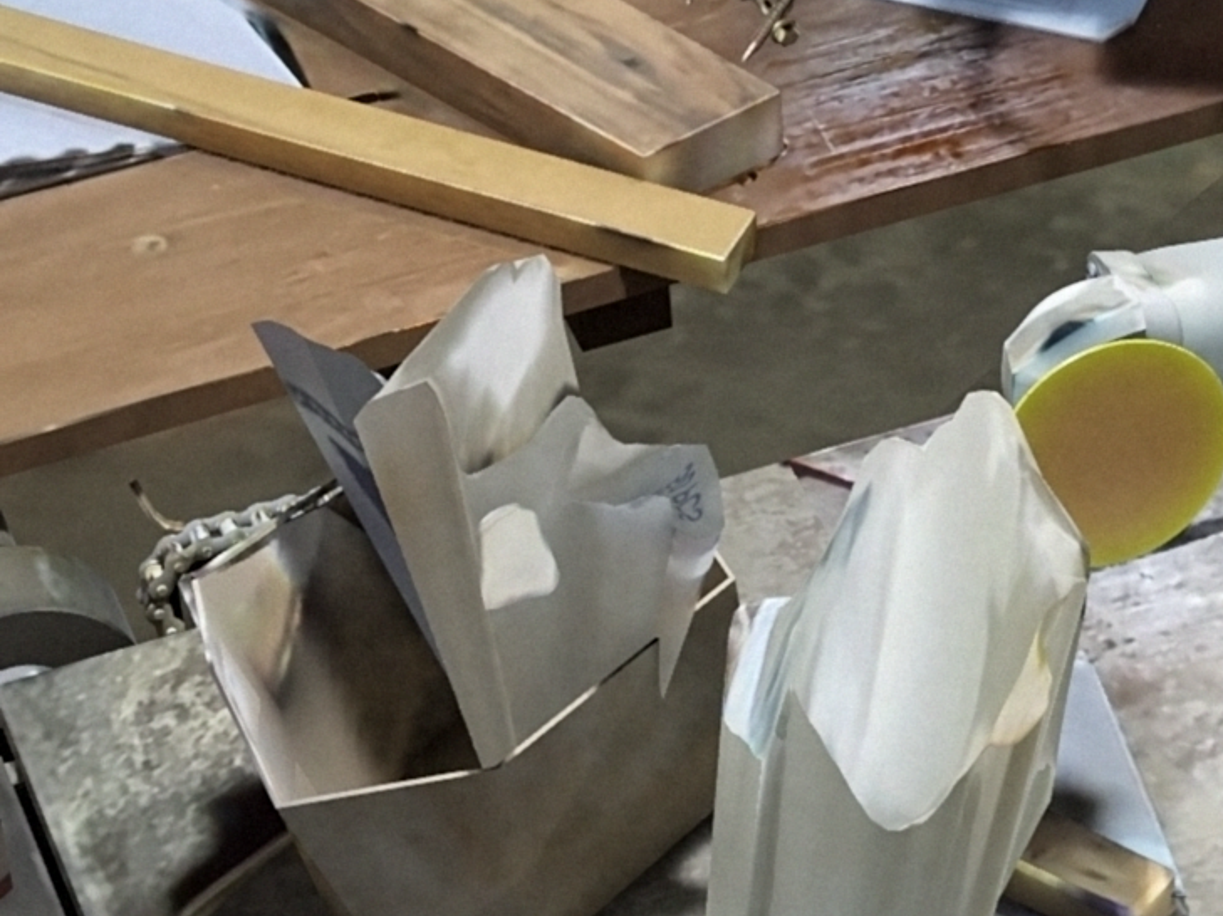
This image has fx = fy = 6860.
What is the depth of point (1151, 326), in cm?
266.1
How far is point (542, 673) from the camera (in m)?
2.481
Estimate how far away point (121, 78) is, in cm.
286.5
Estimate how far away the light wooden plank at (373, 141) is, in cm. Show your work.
Real span ≈ 3.7 cm
Edges: (360, 192), (383, 109)
Apparent span = sqrt((383 - 360)^2 + (192 - 109)^2) = 86 px
Depth = focal length * real span / apparent span = 6860 * 3.7 / 86 = 295.1 cm
